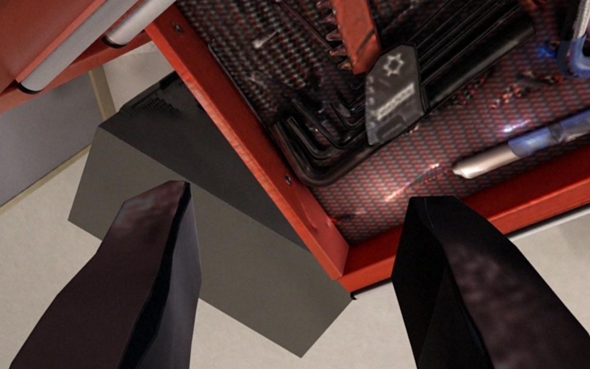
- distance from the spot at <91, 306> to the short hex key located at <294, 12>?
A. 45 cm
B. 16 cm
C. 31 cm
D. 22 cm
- D
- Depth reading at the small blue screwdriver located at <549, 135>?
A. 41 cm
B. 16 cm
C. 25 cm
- C
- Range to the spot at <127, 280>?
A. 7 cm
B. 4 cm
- A
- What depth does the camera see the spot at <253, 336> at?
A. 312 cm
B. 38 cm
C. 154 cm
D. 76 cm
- C
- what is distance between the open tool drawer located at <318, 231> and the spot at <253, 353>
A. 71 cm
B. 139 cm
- B
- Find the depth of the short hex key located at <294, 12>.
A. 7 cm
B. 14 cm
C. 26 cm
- C
